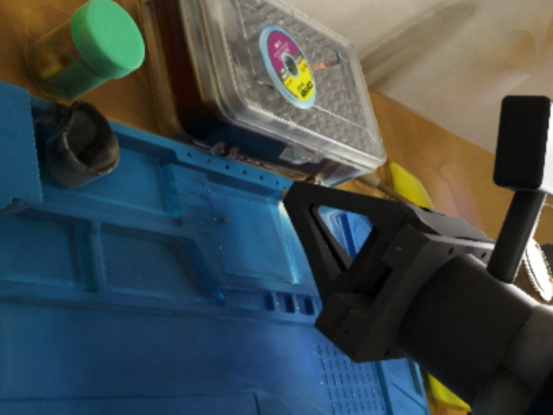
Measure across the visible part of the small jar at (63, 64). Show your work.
Real span ≈ 3.0 cm
Edges: (43, 35), (83, 94)
Apparent span = √((83 - 43)² + (94 - 35)²) = 71 px
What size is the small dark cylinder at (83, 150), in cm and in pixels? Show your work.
Real span ≈ 2.8 cm
Edges: (58, 125), (106, 173)
Apparent span = √((106 - 58)² + (173 - 125)²) = 68 px
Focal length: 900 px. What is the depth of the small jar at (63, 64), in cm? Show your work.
Depth = focal length · real span / apparent span = 900 · 3.0 / 71 = 38.0 cm
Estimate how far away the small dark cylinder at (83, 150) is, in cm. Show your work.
Depth = focal length · real span / apparent span = 900 · 2.8 / 68 = 37.1 cm
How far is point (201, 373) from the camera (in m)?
0.41
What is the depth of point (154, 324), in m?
0.40
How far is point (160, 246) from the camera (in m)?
0.42
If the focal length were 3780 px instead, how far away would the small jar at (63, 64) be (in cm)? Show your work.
Depth = focal length · real span / apparent span = 3780 · 3.0 / 71 = 159.7 cm
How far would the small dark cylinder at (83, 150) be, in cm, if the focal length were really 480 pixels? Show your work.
Depth = focal length · real span / apparent span = 480 · 2.8 / 68 = 19.8 cm
